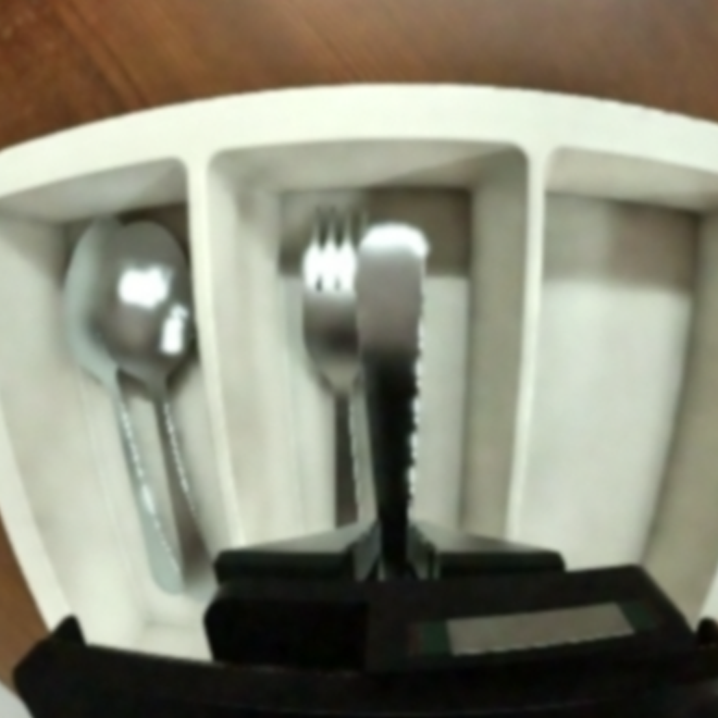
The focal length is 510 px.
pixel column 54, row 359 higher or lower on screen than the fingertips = higher
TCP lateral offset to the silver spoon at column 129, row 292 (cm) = 10.2 left
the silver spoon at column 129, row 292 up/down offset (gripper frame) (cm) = 7.7 up
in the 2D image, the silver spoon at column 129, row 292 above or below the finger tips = above
